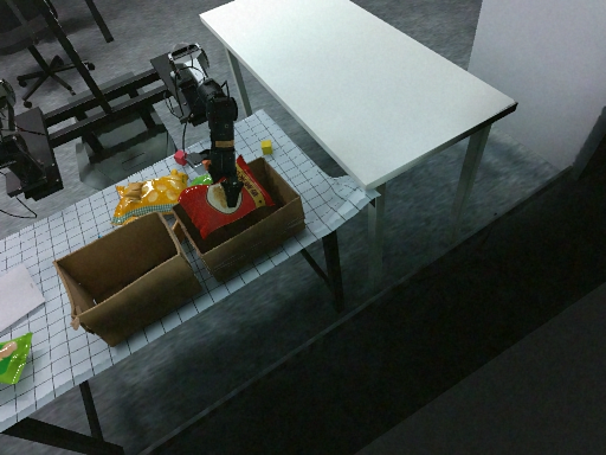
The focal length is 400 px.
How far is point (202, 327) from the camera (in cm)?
187.8
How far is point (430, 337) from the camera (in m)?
1.712
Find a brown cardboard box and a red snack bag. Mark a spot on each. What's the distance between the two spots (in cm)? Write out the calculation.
Brown cardboard box: at (115, 264), depth ≈ 111.0 cm
Red snack bag: at (212, 203), depth ≈ 102.4 cm
Difference across the image ≈ 33.1 cm
Depth difference = 111.0 - 102.4 = 8.6 cm
Straight-line distance = √(difference across the image² + depth difference²) = √(33.1² + 8.6²) = 34.2 cm
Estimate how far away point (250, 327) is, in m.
1.846
